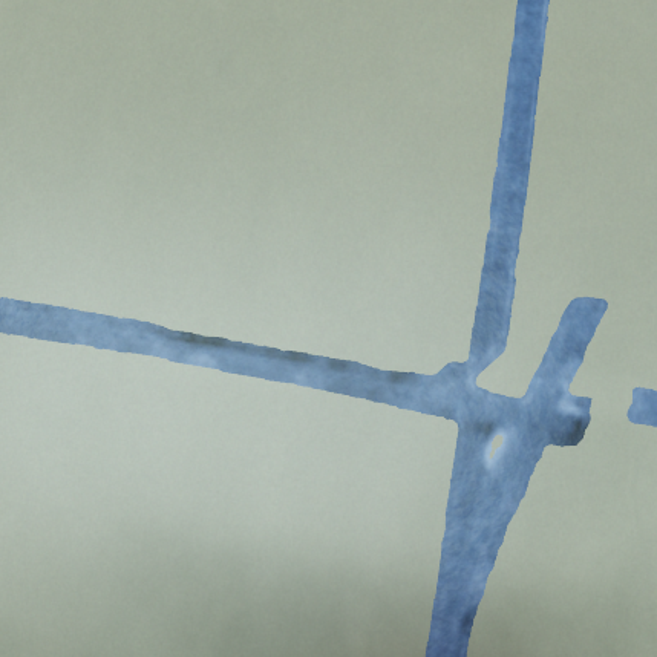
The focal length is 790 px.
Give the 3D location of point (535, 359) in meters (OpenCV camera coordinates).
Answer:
(0.055, 0.008, 0.206)

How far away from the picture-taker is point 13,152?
0.24m

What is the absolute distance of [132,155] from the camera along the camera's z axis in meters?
0.23

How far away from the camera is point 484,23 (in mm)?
222

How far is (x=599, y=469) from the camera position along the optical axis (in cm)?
19.9

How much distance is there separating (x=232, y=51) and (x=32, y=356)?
0.11 meters

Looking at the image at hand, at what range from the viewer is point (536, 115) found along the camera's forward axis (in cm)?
21.6

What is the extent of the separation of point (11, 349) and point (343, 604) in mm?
124

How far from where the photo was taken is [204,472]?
0.702ft

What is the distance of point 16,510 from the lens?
0.724ft

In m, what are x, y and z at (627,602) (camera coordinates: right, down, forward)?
(0.080, 0.075, 0.193)

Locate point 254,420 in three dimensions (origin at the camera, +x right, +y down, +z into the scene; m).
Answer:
(-0.020, 0.025, 0.214)

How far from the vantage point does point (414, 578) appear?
202 mm

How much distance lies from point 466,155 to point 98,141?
11.2cm

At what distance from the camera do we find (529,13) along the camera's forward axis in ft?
0.72
